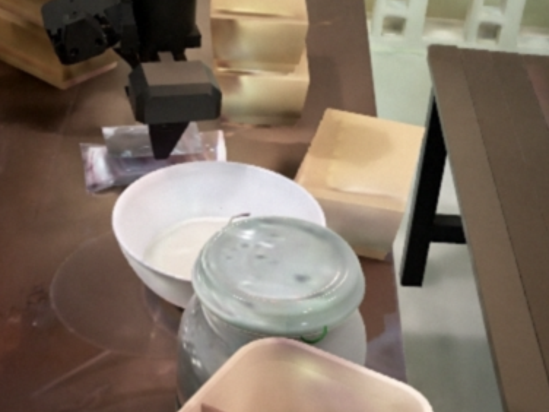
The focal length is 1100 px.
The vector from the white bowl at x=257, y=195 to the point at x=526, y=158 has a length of 76.7 centimetres.
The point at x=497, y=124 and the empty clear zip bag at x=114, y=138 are 80.3 centimetres apart.
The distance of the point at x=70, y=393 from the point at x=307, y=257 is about 19.6 centimetres.
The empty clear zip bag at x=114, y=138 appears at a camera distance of 89.4 centimetres.
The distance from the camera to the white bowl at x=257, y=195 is 81.3 centimetres.
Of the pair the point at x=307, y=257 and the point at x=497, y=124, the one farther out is the point at x=497, y=124.
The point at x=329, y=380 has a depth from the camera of 53.4 centimetres.
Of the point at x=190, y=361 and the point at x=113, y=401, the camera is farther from the point at x=113, y=401.
